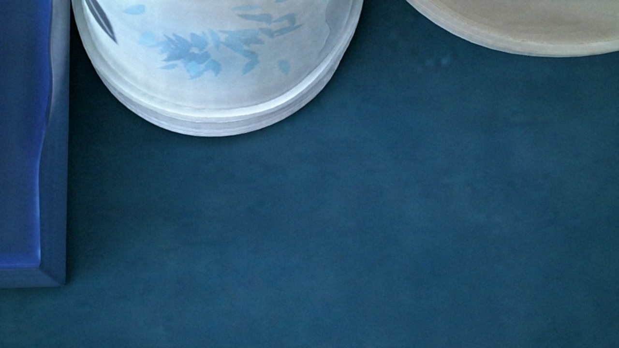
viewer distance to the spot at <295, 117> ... 0.450 meters.
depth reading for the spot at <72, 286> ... 0.442 meters.
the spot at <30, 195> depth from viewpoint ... 0.403 meters.
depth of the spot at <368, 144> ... 0.450 meters.
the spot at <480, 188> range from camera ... 0.449 meters.
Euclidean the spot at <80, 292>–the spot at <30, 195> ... 0.047 meters.
